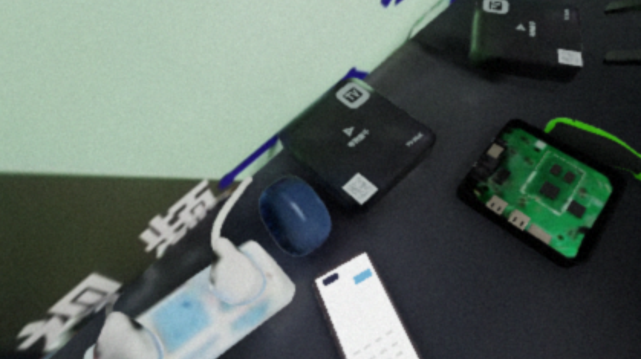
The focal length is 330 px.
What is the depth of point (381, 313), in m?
0.266
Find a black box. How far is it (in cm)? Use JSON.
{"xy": [559, 51], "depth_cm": 35.7}
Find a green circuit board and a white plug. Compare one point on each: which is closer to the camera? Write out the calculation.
Green circuit board: pixel (554, 193), depth ≈ 30.5 cm
White plug: pixel (228, 260), depth ≈ 24.3 cm
Compare the depths: 24.3 < 30.5
Closer to the camera: white plug
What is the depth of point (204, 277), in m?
0.259
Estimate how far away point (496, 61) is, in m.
0.363
